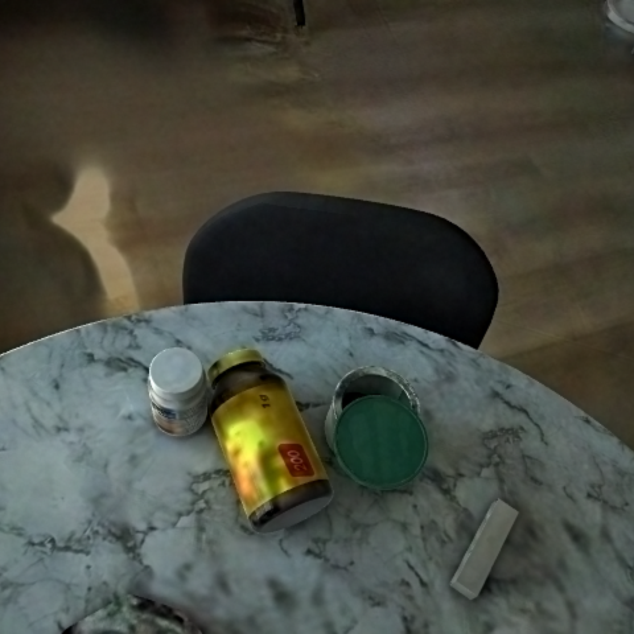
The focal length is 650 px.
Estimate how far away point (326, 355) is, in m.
0.711
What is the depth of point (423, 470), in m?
0.658
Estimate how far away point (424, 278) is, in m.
0.808
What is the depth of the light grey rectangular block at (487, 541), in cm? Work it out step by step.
Actual span ≈ 9.7 cm
Opposite edges: (462, 592), (507, 503)
Span in pixels = sqrt((507 - 462)^2 + (592 - 503)^2) = 100 px
Distance from the camera = focal length * actual span / span in pixels = 650 * 9.7 / 100 = 63.0 cm
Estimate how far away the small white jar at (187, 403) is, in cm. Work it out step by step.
Actual span ≈ 4.9 cm
Opposite edges: (152, 407), (207, 401)
Span in pixels = sqrt((207 - 152)^2 + (407 - 401)^2) = 55 px
Distance from the camera = focal length * actual span / span in pixels = 650 * 4.9 / 55 = 57.9 cm
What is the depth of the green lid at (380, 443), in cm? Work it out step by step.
Actual span ≈ 9.0 cm
Opposite edges: (380, 395), (380, 490)
Span in pixels = 490 - 395 = 95 px
Distance from the camera = focal length * actual span / span in pixels = 650 * 9.0 / 95 = 61.6 cm
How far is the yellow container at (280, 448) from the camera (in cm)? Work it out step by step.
Actual span ≈ 15.4 cm
Opposite edges: (235, 365), (298, 522)
Span in pixels = sqrt((298 - 235)^2 + (522 - 365)^2) = 169 px
Distance from the camera = focal length * actual span / span in pixels = 650 * 15.4 / 169 = 59.2 cm
